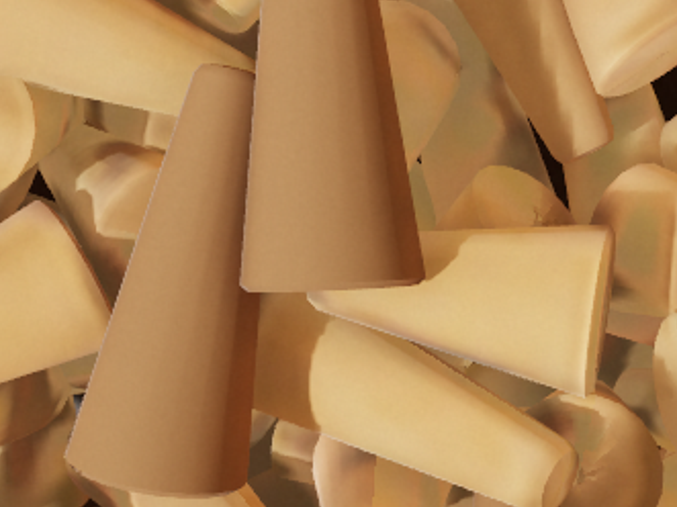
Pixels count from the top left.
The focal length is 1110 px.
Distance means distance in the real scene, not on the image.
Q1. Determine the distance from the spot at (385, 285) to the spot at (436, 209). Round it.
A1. 5 cm.

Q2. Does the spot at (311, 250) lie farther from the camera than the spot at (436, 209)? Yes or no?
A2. No.

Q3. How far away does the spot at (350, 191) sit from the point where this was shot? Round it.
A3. 10 cm.

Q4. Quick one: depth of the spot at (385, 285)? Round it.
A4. 10 cm.

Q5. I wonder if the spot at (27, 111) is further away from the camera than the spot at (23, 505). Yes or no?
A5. No.

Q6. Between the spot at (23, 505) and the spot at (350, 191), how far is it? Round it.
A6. 7 cm.

